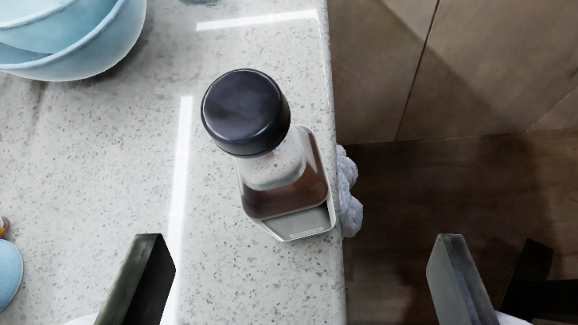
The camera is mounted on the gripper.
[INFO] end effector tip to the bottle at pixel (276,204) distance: 11 centimeters
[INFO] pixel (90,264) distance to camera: 37 centimeters
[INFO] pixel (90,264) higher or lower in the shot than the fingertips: lower
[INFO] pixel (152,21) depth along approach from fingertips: 40 centimeters
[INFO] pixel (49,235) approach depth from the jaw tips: 17 centimeters
